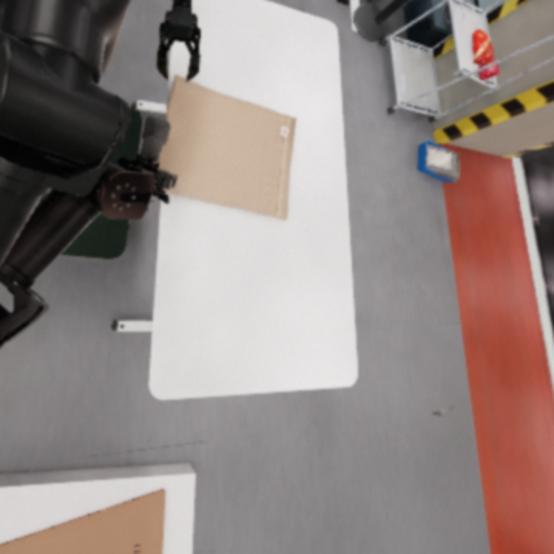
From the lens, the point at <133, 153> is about 1.27 meters away.
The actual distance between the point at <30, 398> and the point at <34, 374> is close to 0.09 meters.
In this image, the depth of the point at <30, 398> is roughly 1.38 meters.
